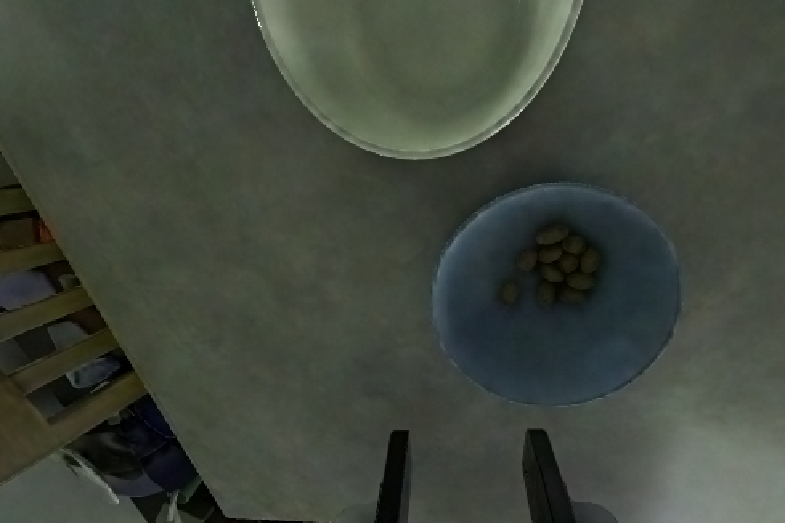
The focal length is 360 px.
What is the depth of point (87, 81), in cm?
28.6
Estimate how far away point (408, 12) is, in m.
0.227
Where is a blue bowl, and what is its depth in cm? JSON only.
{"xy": [625, 307], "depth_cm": 26.1}
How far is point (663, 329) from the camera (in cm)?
22.4
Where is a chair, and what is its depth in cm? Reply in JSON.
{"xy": [0, 440], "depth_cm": 38.5}
